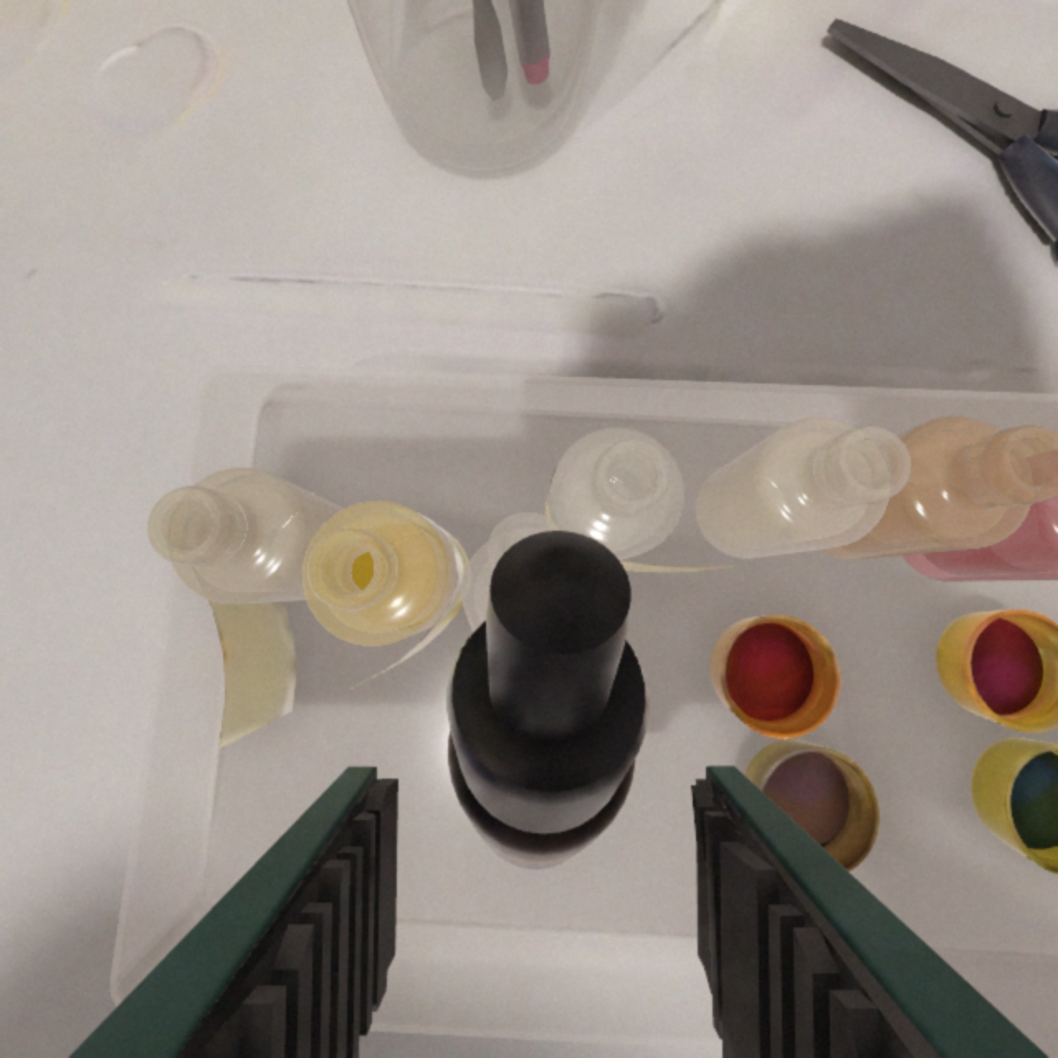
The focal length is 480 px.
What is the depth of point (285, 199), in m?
0.137
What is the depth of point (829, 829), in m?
0.110
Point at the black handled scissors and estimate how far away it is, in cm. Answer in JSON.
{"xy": [1010, 124], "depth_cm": 13.4}
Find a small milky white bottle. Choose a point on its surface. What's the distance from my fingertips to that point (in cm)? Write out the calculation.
Where the fingertips would meet: pixel (542, 860), depth ≈ 6.5 cm
Small milky white bottle: pixel (797, 508), depth ≈ 8.6 cm
Ahead = object depth - fingertip depth = 8.6 - 6.5 = 2.1 cm
Right of the fingertips ≈ 4.6 cm
Down from the fingertips ≈ -4.9 cm
Straight-line distance = sqrt(ahead^2 + right^2 + down^2) = sqrt(2.1^2 + 4.6^2 + (-4.9)^2) = 7.0 cm
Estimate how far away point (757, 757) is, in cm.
11.2
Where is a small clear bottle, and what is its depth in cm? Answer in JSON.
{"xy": [610, 506], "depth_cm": 7.9}
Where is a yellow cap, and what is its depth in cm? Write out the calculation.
Location: (1010, 667)
Opposite edges: (996, 611), (996, 722)
Apparent span = 722 - 611 = 111 px
True span ≈ 2.4 cm
Depth = focal length * true span / apparent span = 480 * 2.4 / 111 = 10.4 cm
